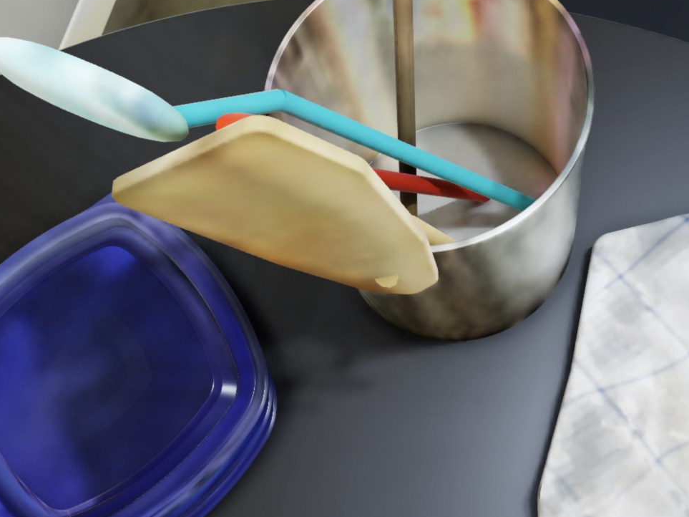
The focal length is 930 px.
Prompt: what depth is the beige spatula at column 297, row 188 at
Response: 10.5 inches

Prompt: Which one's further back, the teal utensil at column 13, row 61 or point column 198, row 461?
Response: point column 198, row 461

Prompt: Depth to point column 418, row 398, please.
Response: 19.6 inches

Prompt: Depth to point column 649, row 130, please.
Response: 20.4 inches

